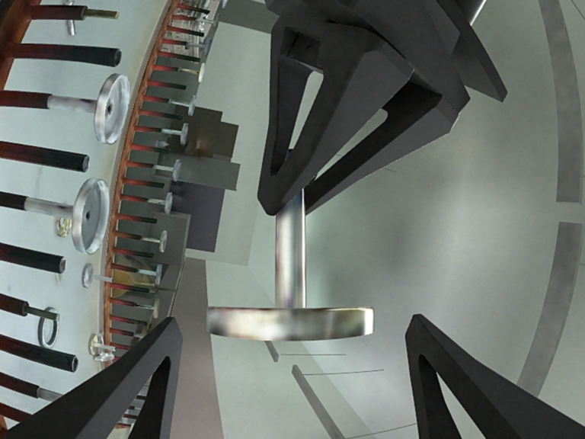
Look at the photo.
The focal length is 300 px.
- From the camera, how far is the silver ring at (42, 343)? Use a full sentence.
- The range from the camera to the silver ring at (42, 343) is 0.380 m.
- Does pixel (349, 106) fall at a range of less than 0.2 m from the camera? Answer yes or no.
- yes
